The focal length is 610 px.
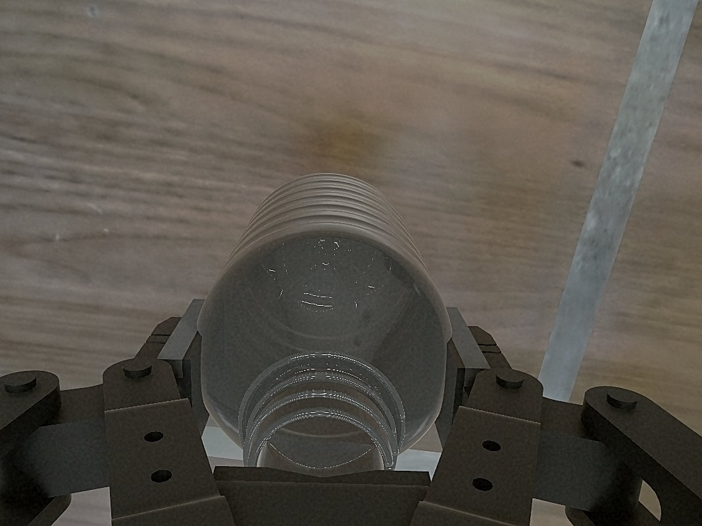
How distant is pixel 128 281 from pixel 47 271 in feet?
0.120

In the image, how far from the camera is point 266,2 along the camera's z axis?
243 mm

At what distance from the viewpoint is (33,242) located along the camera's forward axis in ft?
0.885

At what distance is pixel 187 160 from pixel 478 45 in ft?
0.427

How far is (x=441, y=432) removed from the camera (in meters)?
0.134

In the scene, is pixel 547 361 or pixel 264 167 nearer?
pixel 264 167

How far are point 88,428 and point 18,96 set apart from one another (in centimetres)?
19.9

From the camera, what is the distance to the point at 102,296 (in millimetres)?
279

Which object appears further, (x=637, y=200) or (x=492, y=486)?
(x=637, y=200)

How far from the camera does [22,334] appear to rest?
11.14 inches

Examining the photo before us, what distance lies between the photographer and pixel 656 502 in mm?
325

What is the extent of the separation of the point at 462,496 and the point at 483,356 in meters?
0.054

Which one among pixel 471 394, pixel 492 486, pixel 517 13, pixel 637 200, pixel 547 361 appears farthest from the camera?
pixel 547 361

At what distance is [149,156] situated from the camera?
0.853 ft

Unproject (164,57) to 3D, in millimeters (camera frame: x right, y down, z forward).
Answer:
(-76, -84, 248)

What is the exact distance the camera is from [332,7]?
24.5 cm

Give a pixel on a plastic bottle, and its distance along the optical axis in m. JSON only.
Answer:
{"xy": [281, 382], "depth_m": 0.103}

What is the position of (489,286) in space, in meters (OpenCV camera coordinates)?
(0.064, 0.011, 0.284)
